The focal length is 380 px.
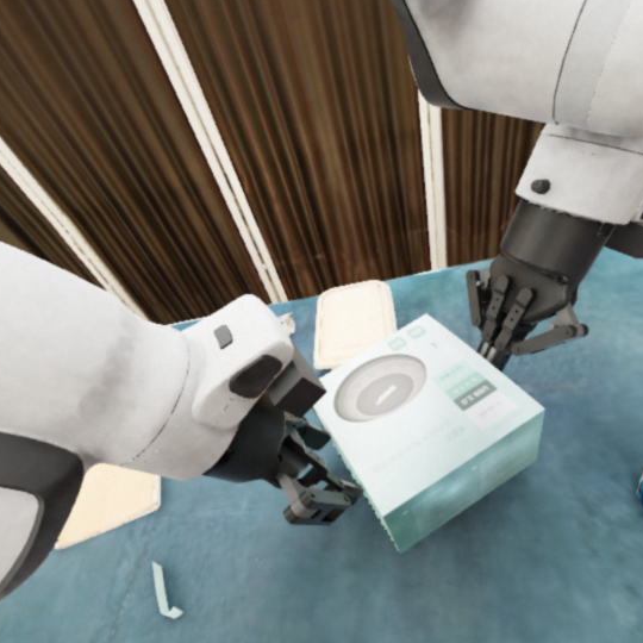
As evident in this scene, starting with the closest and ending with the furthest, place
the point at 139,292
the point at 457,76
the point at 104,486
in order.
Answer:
the point at 457,76, the point at 104,486, the point at 139,292

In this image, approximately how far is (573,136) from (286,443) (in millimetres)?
308

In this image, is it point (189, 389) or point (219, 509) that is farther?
point (219, 509)

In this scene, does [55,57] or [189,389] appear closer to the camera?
[189,389]

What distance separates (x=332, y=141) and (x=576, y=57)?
0.762m

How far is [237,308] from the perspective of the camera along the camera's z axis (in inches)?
10.13

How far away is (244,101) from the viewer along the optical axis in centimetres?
84.0

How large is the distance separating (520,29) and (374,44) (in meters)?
0.715

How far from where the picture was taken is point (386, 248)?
1.091m

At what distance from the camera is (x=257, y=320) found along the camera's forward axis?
9.43 inches

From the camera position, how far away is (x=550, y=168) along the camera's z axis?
11.51 inches

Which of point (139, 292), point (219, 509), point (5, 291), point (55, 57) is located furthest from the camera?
point (139, 292)

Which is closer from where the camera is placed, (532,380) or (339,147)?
(532,380)

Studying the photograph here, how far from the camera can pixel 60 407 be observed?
0.172 meters

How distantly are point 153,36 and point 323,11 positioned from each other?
12.86 inches

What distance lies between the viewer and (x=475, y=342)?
22.52 inches

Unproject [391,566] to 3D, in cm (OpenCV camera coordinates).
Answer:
(7.2, 25.5, 38.7)

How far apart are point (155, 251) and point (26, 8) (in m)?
0.516

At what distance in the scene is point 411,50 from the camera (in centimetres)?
24.8

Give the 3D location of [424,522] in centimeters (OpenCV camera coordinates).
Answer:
(9.2, 18.1, 33.6)

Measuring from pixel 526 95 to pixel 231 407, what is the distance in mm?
251

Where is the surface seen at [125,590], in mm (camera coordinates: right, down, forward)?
(-233, 320, 443)

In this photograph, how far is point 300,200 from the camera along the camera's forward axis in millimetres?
982
